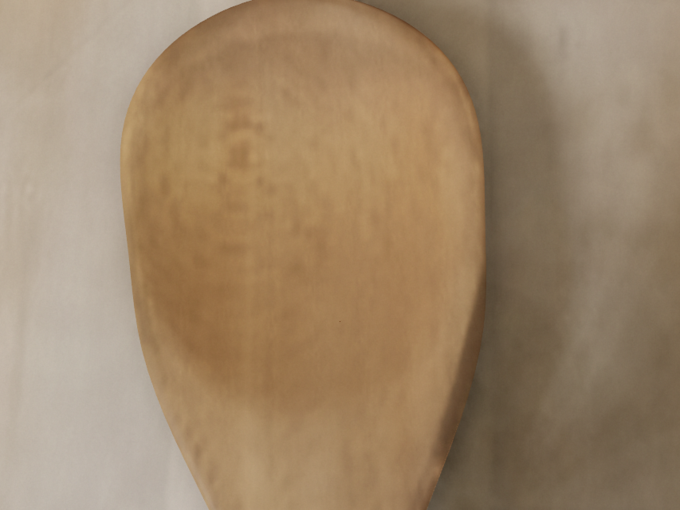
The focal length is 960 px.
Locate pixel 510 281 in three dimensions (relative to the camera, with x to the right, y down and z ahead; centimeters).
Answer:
(3.6, 0.6, 20.4)

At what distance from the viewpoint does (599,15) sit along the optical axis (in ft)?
0.713

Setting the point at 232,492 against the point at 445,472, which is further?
the point at 445,472

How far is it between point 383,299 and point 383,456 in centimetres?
2.8

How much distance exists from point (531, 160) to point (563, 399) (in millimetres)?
52

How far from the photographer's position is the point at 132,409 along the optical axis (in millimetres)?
202

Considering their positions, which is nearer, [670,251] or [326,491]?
[326,491]

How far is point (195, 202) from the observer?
0.572 feet

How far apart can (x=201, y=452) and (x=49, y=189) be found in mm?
87

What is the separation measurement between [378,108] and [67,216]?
78mm

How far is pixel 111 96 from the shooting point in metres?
0.221

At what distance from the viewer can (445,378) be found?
0.525ft

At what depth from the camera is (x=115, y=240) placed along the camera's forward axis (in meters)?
0.212

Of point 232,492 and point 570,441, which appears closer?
point 232,492

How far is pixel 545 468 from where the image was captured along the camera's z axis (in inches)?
7.62

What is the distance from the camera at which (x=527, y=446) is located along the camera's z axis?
195 mm

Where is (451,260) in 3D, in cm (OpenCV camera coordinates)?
(1.9, 0.1, 16.8)
